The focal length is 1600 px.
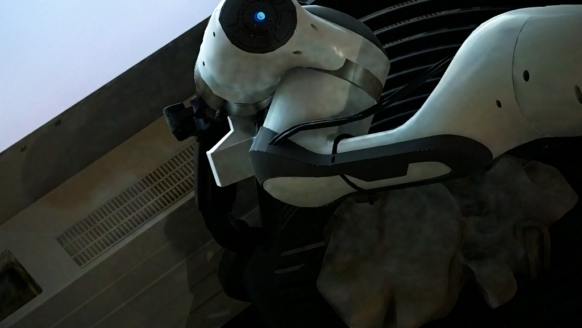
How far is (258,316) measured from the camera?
8.361ft

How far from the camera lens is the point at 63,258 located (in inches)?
77.40

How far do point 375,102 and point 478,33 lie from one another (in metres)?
0.187

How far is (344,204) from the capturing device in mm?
2170

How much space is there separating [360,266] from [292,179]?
1.985 feet

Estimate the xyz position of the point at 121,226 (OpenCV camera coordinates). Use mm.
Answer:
(-210, 78, 1991)

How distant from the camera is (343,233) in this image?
2077 mm

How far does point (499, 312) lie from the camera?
2566 millimetres

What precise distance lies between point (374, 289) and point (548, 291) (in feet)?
0.822

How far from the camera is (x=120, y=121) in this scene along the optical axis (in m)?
2.012

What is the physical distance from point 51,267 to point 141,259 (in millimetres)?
132

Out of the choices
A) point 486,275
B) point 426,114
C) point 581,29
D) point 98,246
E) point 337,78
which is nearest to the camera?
point 581,29

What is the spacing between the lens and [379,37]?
192.0 centimetres

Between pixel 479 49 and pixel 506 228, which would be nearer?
pixel 479 49

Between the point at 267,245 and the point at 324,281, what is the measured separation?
0.116 meters

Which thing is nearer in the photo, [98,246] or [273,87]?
[273,87]

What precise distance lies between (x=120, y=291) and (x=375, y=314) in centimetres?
33.0

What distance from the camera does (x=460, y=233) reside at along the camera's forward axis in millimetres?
2115

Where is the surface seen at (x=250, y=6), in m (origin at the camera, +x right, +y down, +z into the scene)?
(-0.037, -0.144, 1.464)

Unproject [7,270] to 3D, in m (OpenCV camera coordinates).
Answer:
(-0.355, 0.133, 2.009)

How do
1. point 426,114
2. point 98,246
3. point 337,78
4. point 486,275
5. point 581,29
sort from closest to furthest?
point 581,29, point 426,114, point 337,78, point 98,246, point 486,275

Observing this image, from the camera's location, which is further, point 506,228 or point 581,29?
point 506,228

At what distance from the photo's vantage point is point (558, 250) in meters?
2.159
